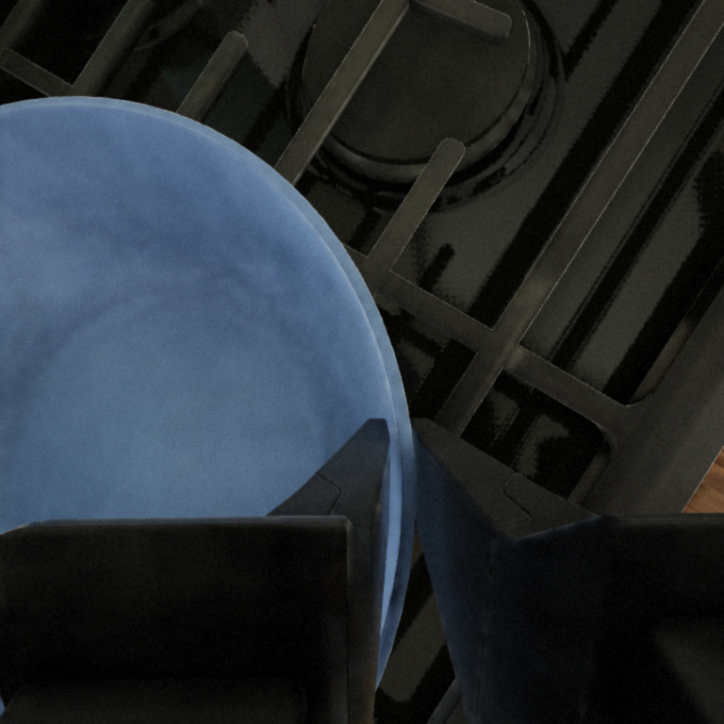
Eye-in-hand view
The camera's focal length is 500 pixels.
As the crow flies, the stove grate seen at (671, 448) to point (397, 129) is 16.7 cm.
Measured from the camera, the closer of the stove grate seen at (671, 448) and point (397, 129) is the stove grate seen at (671, 448).
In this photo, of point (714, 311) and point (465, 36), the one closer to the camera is point (714, 311).
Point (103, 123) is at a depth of 11.6 cm.
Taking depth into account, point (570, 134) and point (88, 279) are 21.6 cm apart.
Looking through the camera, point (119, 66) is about 21.8 cm away.
